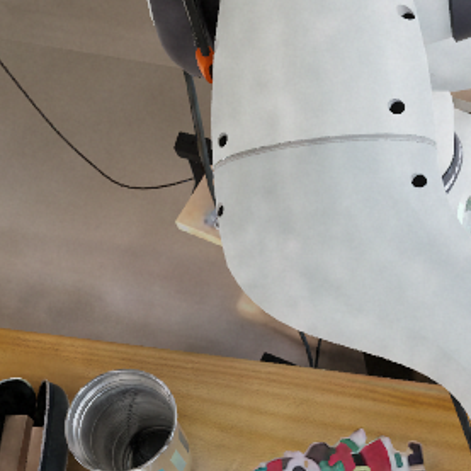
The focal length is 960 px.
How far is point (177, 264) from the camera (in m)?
2.10
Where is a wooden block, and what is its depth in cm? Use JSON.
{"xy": [4, 470], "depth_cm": 93.4}
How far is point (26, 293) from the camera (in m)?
2.19
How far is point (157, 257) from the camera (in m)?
2.12
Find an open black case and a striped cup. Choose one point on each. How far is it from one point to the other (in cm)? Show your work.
Open black case: pixel (0, 402), depth ≈ 97.1 cm
Striped cup: pixel (131, 422), depth ≈ 91.0 cm
Difference across the image ≈ 13.4 cm
Depth difference = 97.1 - 91.0 = 6.1 cm
Distance = √(difference across the image² + depth difference²) = √(13.4² + 6.1²) = 14.7 cm
